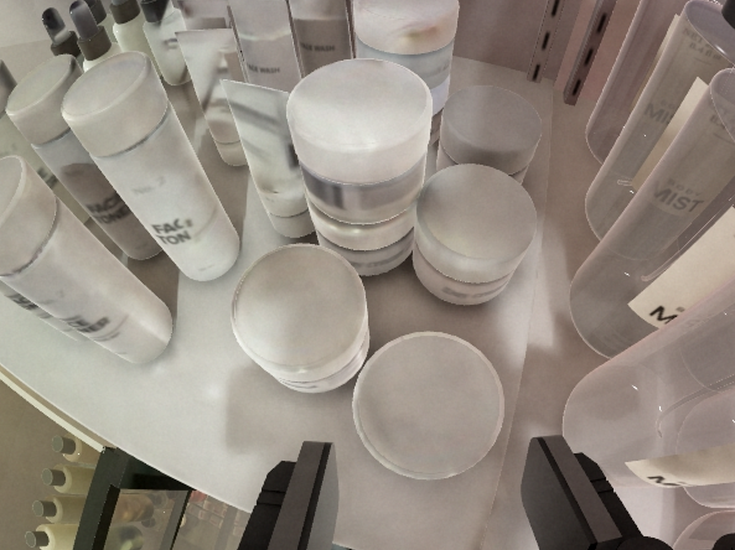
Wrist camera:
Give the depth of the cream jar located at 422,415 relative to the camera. Roughly 0.120 meters.
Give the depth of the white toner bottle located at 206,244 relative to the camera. Roughly 0.166 meters.
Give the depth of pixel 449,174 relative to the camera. Roughly 0.159 meters.
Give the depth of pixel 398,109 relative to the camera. Roughly 0.120 meters.
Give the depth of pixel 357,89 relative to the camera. Roughly 0.126 meters.
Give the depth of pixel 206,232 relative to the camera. Roughly 0.161 meters.
